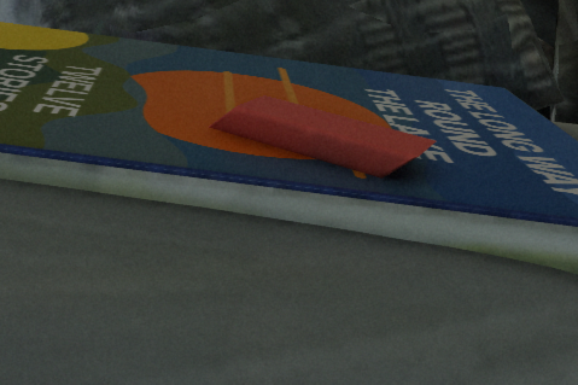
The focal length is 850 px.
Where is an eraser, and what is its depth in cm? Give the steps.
Position in the image: (316, 129)
Edges: (229, 111), (412, 160)
Apparent size = √((412 - 229)² + (160 - 111)²) = 189 px
Real size ≈ 5.9 cm
Depth = focal length × real size / apparent size = 850 × 5.9 / 189 = 26.5 cm
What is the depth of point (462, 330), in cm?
21.4
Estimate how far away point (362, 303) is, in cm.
21.2
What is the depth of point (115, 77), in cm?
32.0
